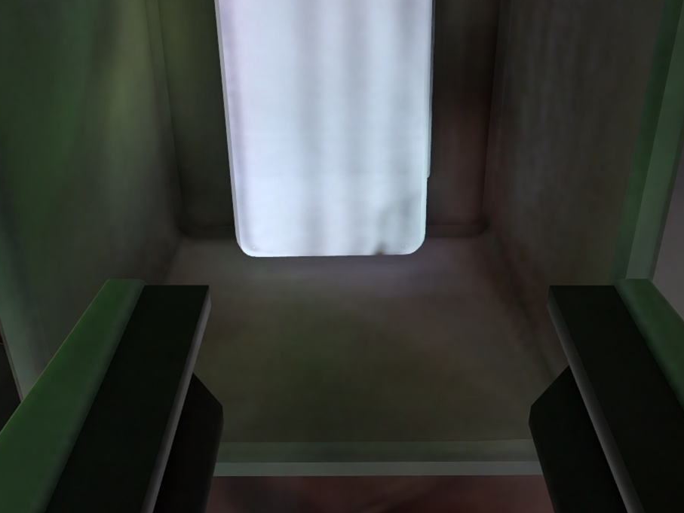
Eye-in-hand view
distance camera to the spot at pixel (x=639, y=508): 0.061 m
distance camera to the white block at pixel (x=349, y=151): 0.249 m
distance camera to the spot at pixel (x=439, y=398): 0.229 m
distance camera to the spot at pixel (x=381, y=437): 0.218 m
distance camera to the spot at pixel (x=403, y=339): 0.250 m
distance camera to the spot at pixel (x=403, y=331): 0.253 m
